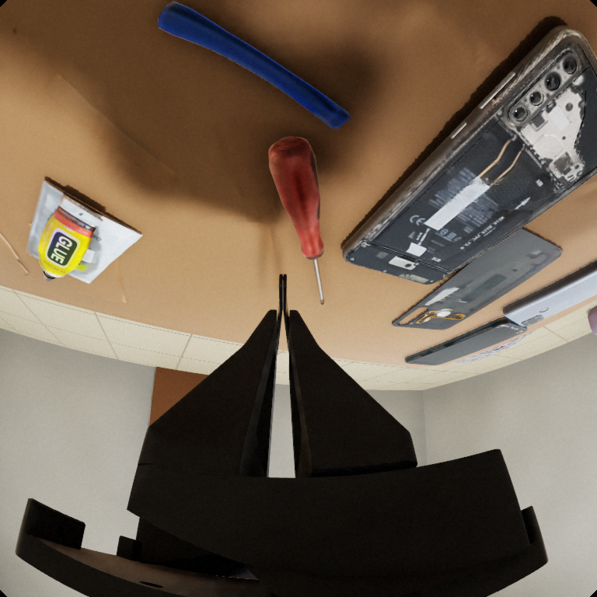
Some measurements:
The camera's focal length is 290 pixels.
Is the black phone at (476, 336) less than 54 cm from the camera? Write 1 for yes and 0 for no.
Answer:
1
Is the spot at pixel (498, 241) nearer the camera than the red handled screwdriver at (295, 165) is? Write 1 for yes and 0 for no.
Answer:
0
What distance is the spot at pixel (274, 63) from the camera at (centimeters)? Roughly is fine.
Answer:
7 cm
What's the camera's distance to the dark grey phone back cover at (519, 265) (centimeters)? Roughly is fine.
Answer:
16 cm
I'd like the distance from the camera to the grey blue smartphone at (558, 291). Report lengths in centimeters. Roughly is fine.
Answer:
18 cm
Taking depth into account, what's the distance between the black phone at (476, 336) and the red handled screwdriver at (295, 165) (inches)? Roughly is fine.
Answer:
12 in
